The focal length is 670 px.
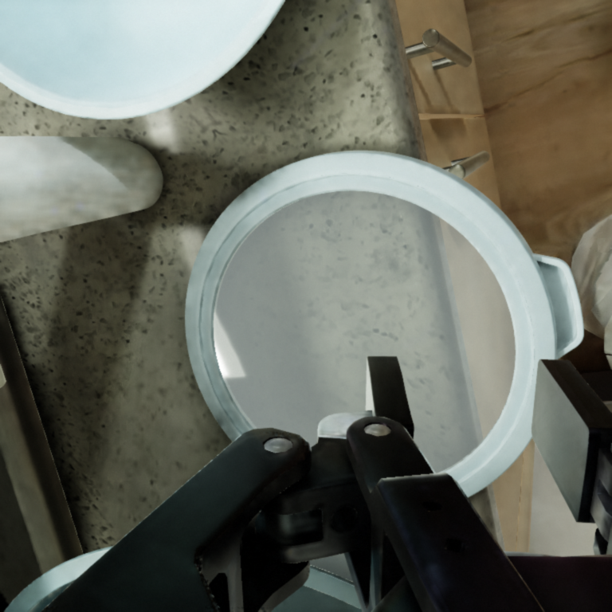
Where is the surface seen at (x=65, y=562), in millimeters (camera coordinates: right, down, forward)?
(-96, 103, 269)

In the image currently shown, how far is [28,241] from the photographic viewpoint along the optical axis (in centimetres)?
39.4

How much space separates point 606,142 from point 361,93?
34.83 inches

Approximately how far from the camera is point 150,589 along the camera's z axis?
8.4 cm

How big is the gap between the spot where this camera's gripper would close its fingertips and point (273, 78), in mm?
207

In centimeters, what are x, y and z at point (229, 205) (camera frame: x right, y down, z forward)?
(-3.8, -5.0, 33.1)

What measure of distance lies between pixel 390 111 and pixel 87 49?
14.1cm

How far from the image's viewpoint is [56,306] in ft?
1.311

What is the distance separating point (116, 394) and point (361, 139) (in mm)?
210

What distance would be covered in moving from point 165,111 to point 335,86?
9.1 centimetres

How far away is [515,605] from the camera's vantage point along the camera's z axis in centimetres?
7.5

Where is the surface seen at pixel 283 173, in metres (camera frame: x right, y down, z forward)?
(-0.011, -0.063, 0.318)

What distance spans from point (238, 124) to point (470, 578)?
285mm

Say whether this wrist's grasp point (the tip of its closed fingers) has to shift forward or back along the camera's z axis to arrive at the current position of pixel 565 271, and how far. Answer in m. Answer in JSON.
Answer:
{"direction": "forward", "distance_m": 0.123}

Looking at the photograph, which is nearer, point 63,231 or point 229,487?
point 229,487

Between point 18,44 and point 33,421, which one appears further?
point 33,421

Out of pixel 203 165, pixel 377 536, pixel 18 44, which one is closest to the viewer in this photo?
pixel 377 536

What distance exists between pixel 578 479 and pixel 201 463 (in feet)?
0.952

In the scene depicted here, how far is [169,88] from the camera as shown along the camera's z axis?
253mm

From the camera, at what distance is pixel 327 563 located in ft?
0.803

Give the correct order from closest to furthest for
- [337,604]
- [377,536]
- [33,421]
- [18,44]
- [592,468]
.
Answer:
[377,536]
[592,468]
[18,44]
[337,604]
[33,421]

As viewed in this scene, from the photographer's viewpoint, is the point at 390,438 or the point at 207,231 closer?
the point at 390,438

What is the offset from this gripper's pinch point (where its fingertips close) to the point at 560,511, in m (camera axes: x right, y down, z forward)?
(0.257, 0.218, 0.613)

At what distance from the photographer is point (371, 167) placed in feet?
0.993

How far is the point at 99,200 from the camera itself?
30.7 cm

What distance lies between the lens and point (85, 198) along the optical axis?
29.7cm

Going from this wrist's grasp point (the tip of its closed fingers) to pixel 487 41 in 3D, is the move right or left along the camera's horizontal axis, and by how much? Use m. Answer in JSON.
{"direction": "right", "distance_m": 0.251}
